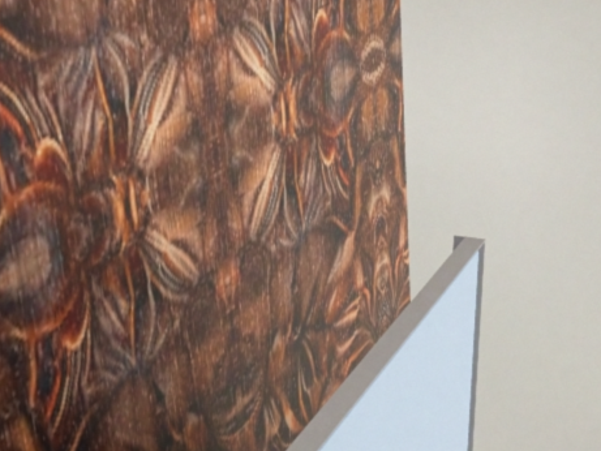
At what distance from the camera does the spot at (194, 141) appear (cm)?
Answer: 41.1 cm
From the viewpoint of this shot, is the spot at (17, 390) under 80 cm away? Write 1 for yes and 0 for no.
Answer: 1
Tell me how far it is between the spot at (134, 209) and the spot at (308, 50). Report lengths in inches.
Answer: 5.4 in
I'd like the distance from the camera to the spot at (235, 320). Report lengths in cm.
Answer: 45.5 cm
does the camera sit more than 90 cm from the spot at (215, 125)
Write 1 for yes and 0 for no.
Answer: 0
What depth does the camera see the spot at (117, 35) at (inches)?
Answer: 14.2 in
